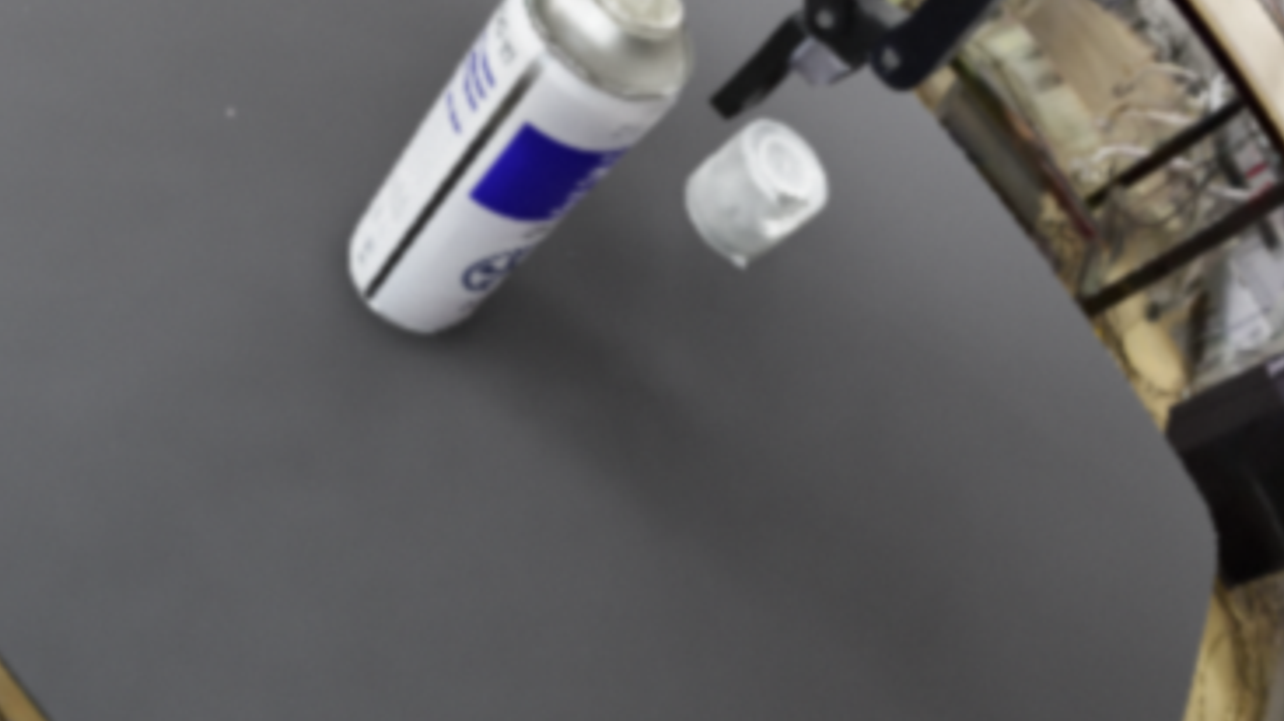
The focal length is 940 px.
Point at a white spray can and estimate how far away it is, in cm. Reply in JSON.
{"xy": [516, 152], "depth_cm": 28.5}
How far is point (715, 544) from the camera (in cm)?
41.3
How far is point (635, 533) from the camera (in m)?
0.396
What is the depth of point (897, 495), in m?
0.482
